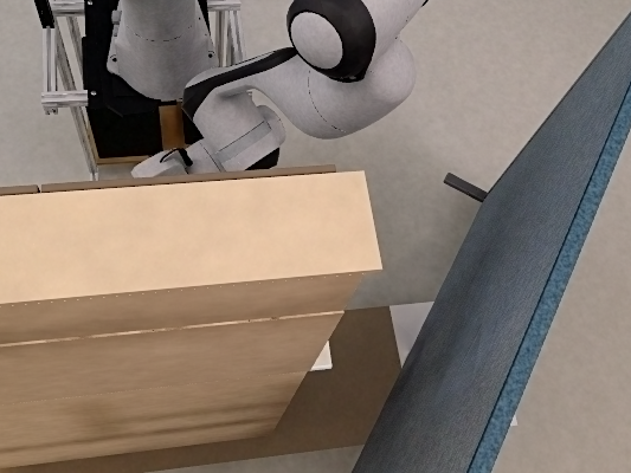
I'm trying to figure out if the cupboard door at [56, 187] or the point at [454, 127] is closer to the camera. Which?
the cupboard door at [56, 187]
how far between the cupboard door at [56, 187] and the point at [454, 127]
5.2ft
Please tell me the depth of the point at [538, 4] as seen from the camera.
7.8ft
In the actual world, the point at [622, 438] is how far from the point at [252, 324]?
4.5ft
From where this photo was taken, how far away is the point at [252, 324]?
2.8ft
Between the point at [543, 215] and the point at [622, 438], which is at greater depth?
the point at [622, 438]
Is the gap between the camera and the point at [342, 69] smaller than 4.8ft? Write 1 for yes and 0 for no.
1
